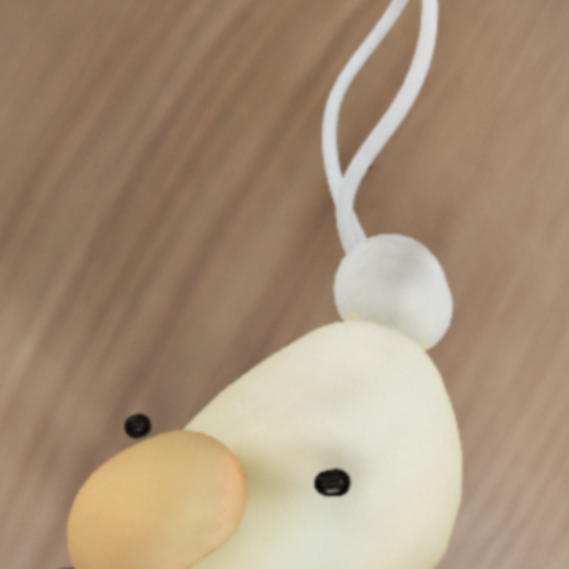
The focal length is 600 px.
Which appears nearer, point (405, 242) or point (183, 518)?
point (183, 518)

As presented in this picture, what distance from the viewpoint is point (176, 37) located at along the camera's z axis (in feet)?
0.37

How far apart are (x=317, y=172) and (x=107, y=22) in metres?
0.05

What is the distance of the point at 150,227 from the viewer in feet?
0.36

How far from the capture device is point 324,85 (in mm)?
111

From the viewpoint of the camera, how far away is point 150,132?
11.0 centimetres

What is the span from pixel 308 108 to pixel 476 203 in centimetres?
3.7

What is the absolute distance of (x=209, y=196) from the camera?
0.359 feet

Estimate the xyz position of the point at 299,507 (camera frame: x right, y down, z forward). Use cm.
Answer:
(0.1, 1.7, 4.3)

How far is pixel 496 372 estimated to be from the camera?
0.11 meters

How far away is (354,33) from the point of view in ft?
0.37

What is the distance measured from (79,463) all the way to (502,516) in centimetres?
8.4

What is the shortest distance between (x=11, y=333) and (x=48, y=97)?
0.05 m

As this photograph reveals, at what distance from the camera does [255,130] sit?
11.1cm

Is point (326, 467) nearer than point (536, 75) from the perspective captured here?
Yes

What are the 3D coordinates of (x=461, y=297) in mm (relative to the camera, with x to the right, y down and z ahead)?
(33, 2, 109)

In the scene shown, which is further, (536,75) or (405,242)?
(536,75)

